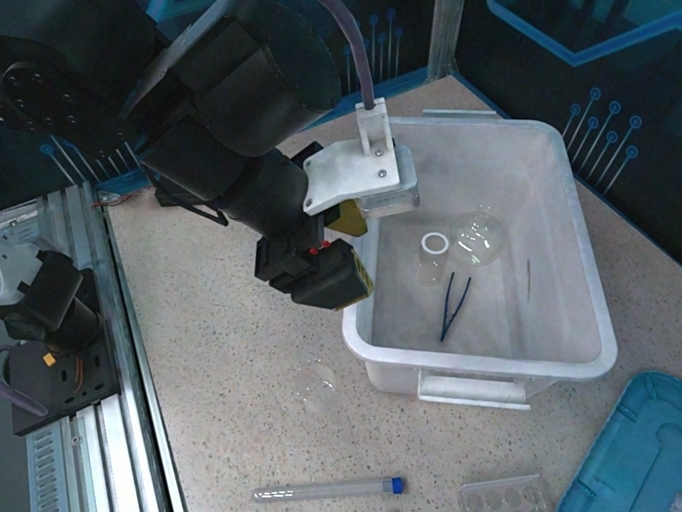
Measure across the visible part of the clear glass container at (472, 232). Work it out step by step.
Real size: about 7.9 cm
Edge pixels: (462, 213), (488, 263)
Size in pixels = sqrt((488 - 462)^2 + (263 - 213)^2) = 56 px
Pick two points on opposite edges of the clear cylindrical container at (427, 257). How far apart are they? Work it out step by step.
Real size: about 4.1 cm
Edge pixels: (415, 256), (447, 261)
Size in pixels = sqrt((447 - 415)^2 + (261 - 256)^2) = 32 px
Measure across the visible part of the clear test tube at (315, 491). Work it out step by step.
Real size: about 15.0 cm
Edge pixels: (251, 496), (392, 486)
Size in pixels = sqrt((392 - 251)^2 + (496 - 486)^2) = 141 px
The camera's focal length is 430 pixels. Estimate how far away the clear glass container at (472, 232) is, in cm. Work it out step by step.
Depth = focal length * real size / size in pixels = 430 * 7.9 / 56 = 60.7 cm
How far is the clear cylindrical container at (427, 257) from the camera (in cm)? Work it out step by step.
Depth = focal length * real size / size in pixels = 430 * 4.1 / 32 = 55.1 cm
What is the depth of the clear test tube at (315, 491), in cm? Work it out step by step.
Depth = focal length * real size / size in pixels = 430 * 15.0 / 141 = 45.7 cm
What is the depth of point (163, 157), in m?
0.249
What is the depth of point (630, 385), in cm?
51.7
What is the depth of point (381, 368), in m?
0.438
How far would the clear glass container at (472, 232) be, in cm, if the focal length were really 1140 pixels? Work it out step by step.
Depth = focal length * real size / size in pixels = 1140 * 7.9 / 56 = 160.8 cm
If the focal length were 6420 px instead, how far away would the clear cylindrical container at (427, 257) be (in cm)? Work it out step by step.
Depth = focal length * real size / size in pixels = 6420 * 4.1 / 32 = 822.6 cm
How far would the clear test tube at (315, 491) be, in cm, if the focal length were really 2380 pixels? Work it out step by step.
Depth = focal length * real size / size in pixels = 2380 * 15.0 / 141 = 253.2 cm
